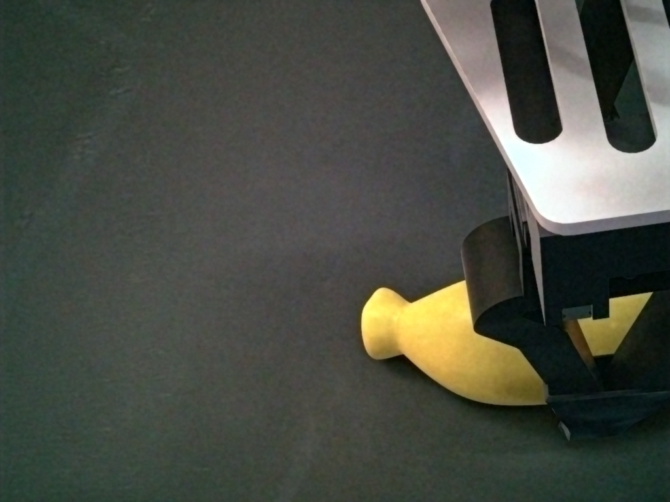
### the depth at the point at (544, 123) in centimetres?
35.0 cm or so.

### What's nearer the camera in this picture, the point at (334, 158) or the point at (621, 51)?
It looks like the point at (621, 51) is nearer.

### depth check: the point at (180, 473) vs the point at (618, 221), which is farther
My answer is the point at (180, 473).

